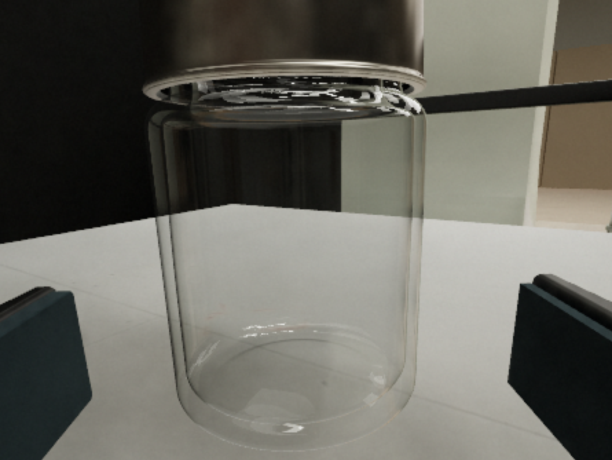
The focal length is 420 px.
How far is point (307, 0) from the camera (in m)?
0.076
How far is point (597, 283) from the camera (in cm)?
22.1
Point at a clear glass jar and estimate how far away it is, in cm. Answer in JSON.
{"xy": [311, 281], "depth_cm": 8.9}
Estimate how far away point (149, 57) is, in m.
0.092
